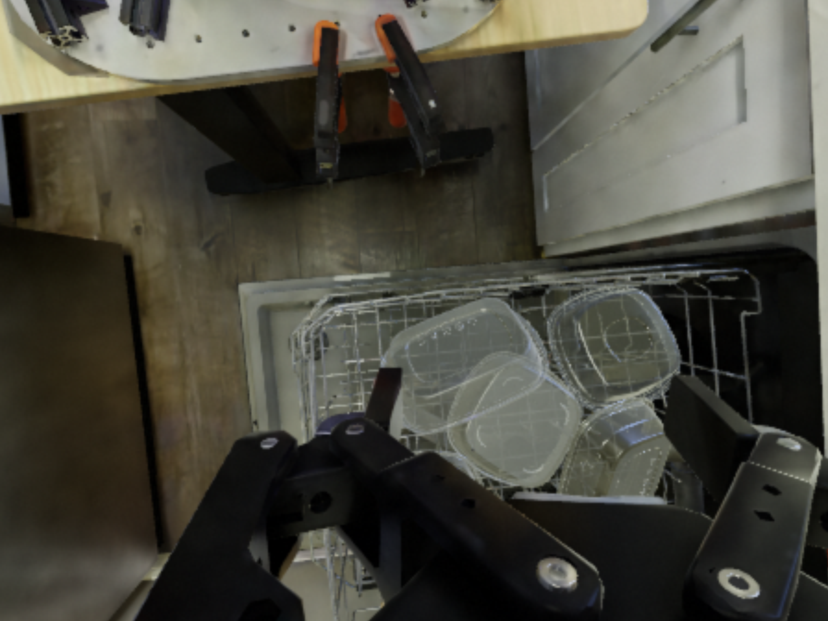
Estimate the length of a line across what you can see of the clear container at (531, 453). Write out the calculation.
Real size ≈ 10.9 cm
Endpoints: (504, 406), (547, 480)
Size in the image = √((547 - 504)² + (480 - 406)²) = 86 px
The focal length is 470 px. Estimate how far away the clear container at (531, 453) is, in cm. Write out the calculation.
Depth = focal length · real size / size in the image = 470 · 10.9 / 86 = 59.6 cm
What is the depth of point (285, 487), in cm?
10.2
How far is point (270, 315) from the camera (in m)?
1.015
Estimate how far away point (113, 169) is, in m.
1.137
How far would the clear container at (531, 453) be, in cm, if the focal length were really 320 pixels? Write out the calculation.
Depth = focal length · real size / size in the image = 320 · 10.9 / 86 = 40.6 cm
